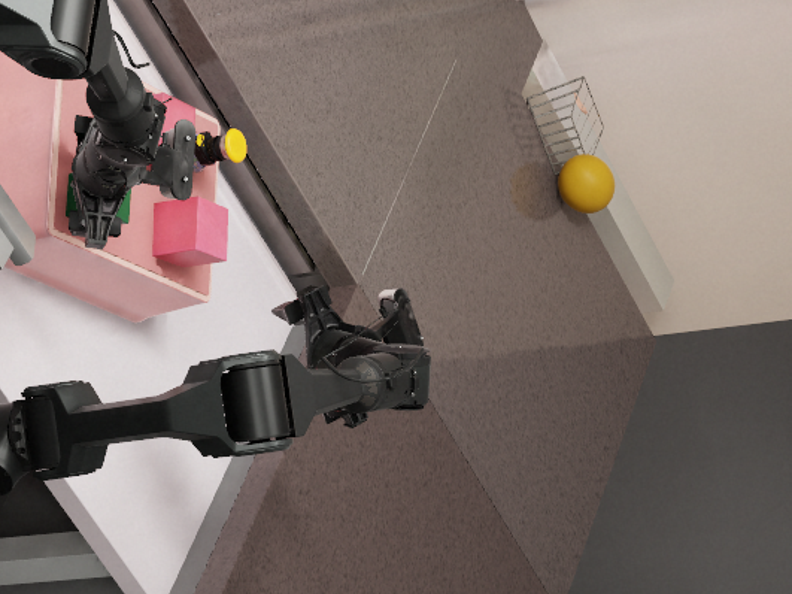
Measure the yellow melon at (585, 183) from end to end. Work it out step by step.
Actual size ≈ 7.8 cm
Edge pixels: (565, 162), (606, 204)
Size in the image = √((606 − 565)² + (204 − 162)²) = 59 px
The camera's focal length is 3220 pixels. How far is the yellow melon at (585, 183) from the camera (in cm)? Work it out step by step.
Distance from the camera = focal length × actual size / size in the image = 3220 × 7.8 / 59 = 425.7 cm
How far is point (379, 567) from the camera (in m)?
3.844
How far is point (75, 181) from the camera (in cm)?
329.7
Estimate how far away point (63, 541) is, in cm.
375.1
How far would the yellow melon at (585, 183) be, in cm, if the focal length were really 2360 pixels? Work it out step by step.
Distance from the camera = focal length × actual size / size in the image = 2360 × 7.8 / 59 = 312.0 cm
